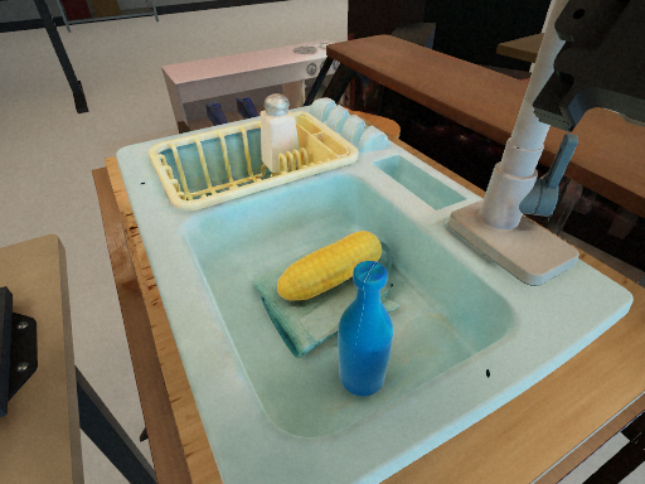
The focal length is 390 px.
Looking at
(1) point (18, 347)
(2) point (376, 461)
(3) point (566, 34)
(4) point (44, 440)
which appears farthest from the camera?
(1) point (18, 347)

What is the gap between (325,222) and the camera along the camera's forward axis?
1.269 ft

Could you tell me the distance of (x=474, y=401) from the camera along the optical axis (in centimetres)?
19.3

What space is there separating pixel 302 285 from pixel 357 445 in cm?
13.2

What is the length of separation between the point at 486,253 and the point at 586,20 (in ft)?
0.650

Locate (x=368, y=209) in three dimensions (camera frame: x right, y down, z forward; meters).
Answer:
(0.043, -0.030, 0.363)

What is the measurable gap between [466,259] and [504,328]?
5.2 centimetres

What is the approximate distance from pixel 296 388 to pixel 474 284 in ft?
0.456

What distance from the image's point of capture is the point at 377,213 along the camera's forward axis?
35.1 cm

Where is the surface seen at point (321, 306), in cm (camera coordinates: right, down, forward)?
(0.0, 5.0, 30.4)

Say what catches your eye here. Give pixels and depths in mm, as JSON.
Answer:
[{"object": "blue bottle", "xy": [362, 345], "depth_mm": 219}, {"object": "faucet", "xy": [537, 266], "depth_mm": 252}, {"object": "yellow dish rack", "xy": [326, 143], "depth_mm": 416}, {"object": "yellow corn", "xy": [336, 260], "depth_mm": 298}, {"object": "salt shaker", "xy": [281, 126], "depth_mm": 403}]

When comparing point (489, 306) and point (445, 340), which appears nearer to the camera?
point (489, 306)

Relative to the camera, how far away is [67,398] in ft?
1.029

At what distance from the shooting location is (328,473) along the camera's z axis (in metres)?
0.170

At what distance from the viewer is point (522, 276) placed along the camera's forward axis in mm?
253

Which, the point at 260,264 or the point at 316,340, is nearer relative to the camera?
the point at 316,340

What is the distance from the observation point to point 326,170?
36.8 centimetres

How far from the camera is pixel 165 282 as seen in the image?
25.9 cm
